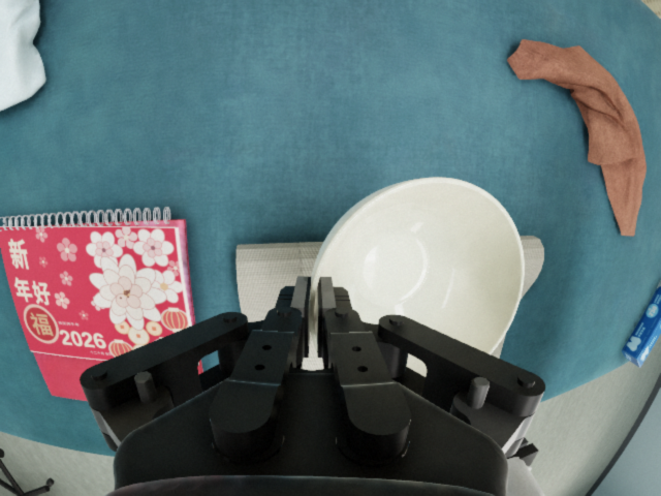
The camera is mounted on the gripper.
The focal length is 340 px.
Find the depth of the reddish-brown cloth near (596,99). (Unit: inches)

11.0 in

Can you tell how far the point at (446,106) is from the camera? (Unit: inches)

11.1 in

From the camera, how far is the red desk calendar near (57,279)? (Unit: inches)

9.6 in

